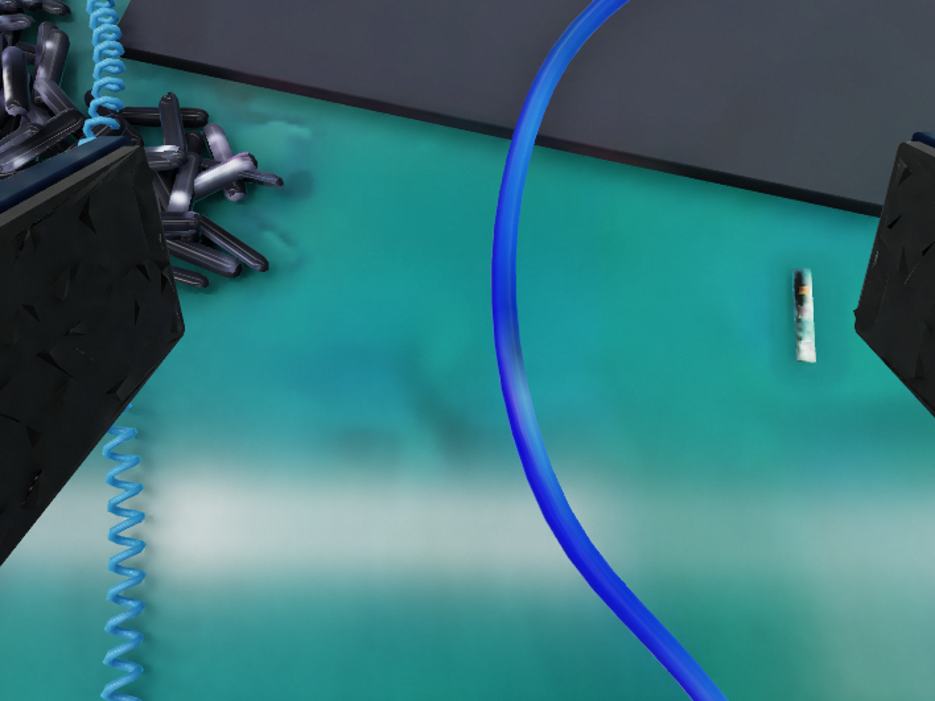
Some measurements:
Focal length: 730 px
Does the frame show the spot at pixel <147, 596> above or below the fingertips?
Below
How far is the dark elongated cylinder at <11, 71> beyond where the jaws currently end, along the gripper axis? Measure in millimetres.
142 millimetres
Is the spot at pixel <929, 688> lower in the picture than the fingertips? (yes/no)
Yes
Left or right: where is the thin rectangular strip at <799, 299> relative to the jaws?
Right
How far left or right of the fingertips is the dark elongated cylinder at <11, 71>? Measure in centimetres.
Left by 14.8 centimetres
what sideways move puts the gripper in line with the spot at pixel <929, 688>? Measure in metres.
Right by 0.094 metres
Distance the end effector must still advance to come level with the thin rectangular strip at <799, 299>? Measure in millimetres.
88 millimetres
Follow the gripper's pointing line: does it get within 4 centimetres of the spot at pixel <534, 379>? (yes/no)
No
